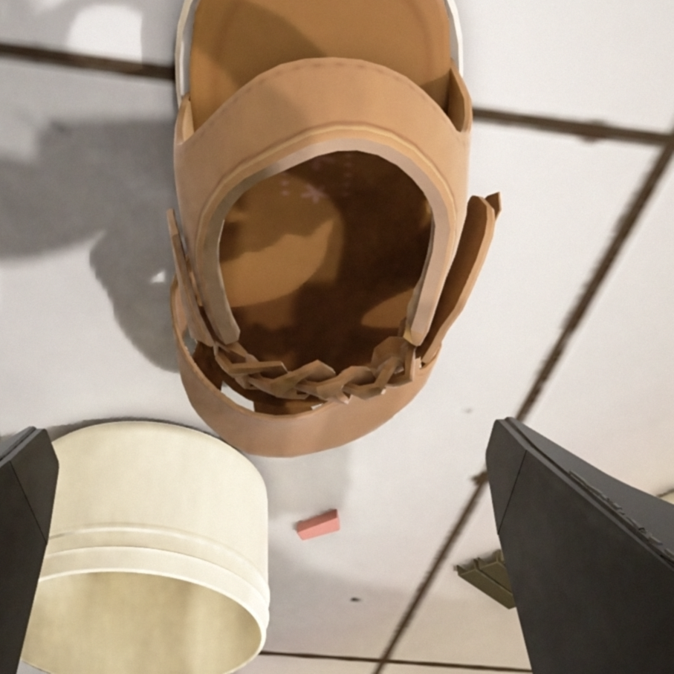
Measured against the claw, the small pink offcut lies right.
The Euclidean distance from the gripper fingertips to the brown sandal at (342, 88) is 5.3 cm.
Seen from the camera, the small pink offcut lies at a depth of 33.4 cm.
Counting only the direction the gripper points, the point at (425, 23) is ahead of the jaw tips by 7.2 cm.
In the left-right direction, the point at (282, 392) is displaced from the claw by 0.2 cm to the right.
